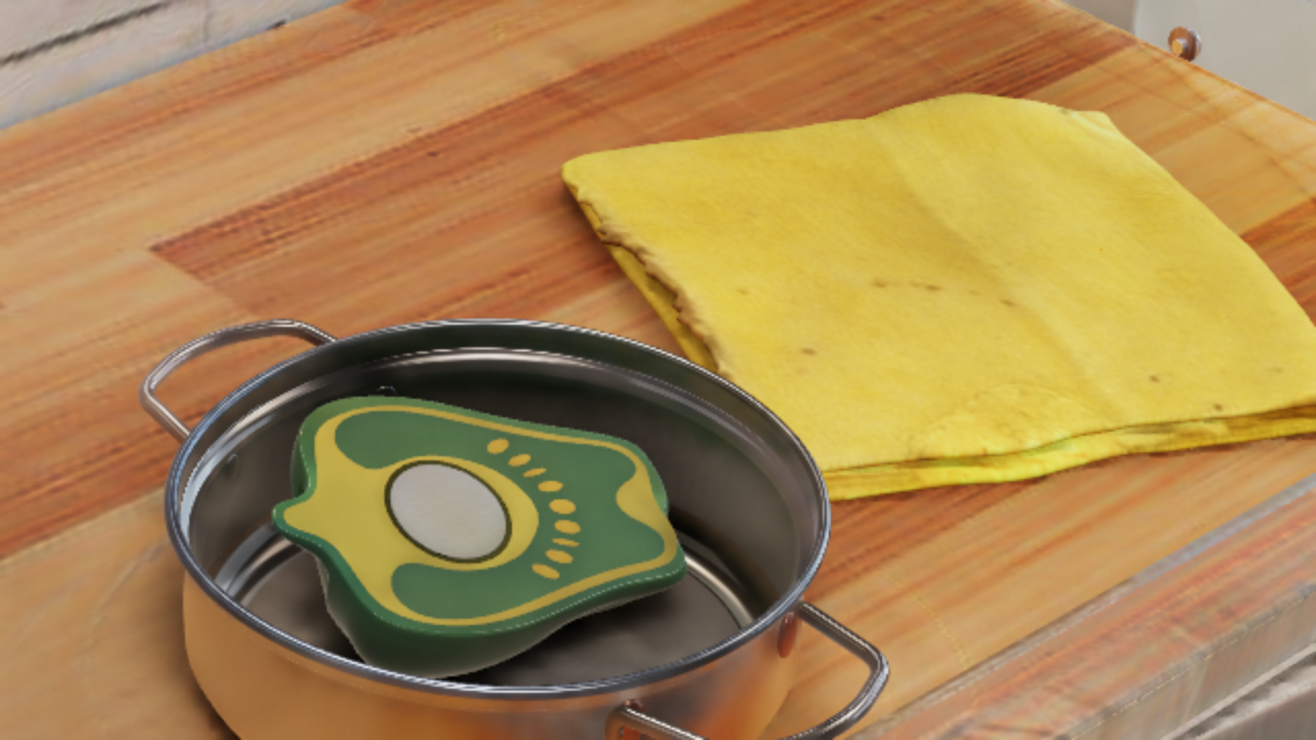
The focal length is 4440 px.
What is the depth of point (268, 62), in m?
0.843
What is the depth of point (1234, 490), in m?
0.735
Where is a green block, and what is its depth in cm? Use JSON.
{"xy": [498, 519], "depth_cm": 67.6}
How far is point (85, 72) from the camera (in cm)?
82.4
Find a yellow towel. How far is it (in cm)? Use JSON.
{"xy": [922, 268], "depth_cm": 78.0}
